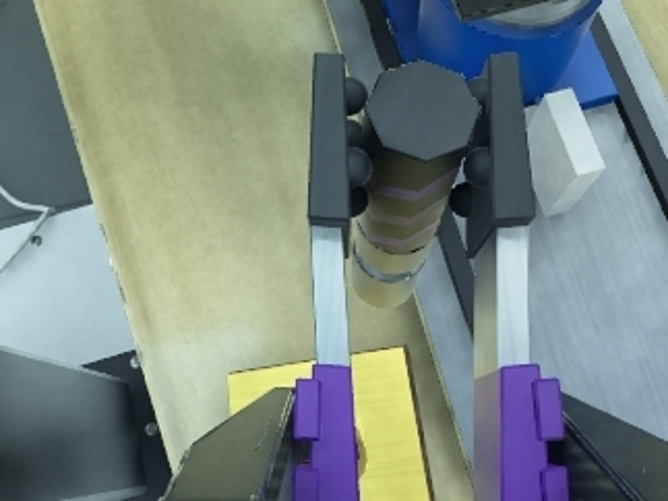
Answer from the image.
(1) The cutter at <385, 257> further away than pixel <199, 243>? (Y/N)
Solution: N
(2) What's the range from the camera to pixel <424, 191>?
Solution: Around 8.2 cm
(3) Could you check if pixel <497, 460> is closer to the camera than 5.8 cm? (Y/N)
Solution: N
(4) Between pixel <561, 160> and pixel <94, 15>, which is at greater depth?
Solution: Pixel <94, 15>
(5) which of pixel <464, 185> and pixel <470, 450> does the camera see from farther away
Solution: Pixel <470, 450>
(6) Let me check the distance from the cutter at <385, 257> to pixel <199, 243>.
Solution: Around 14.4 cm
